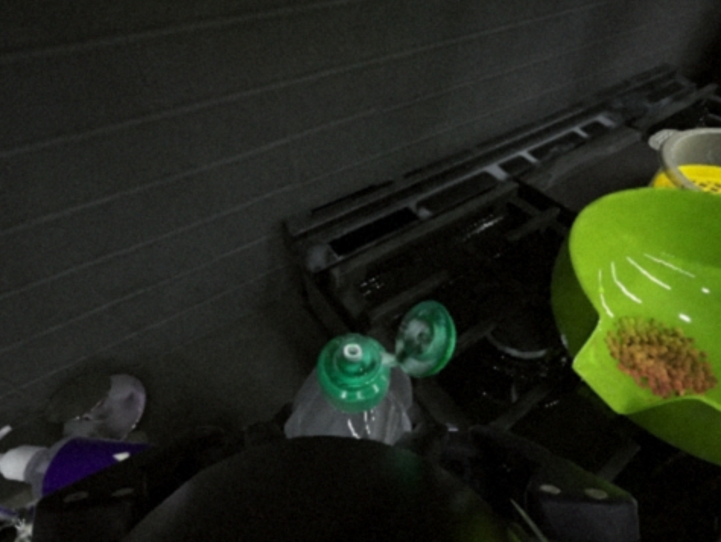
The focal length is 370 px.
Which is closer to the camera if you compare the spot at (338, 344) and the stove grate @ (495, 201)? spot at (338, 344)
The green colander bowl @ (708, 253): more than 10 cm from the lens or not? yep
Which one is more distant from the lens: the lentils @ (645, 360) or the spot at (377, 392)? lentils @ (645, 360)
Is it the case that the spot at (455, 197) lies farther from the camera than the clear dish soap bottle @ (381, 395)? yep
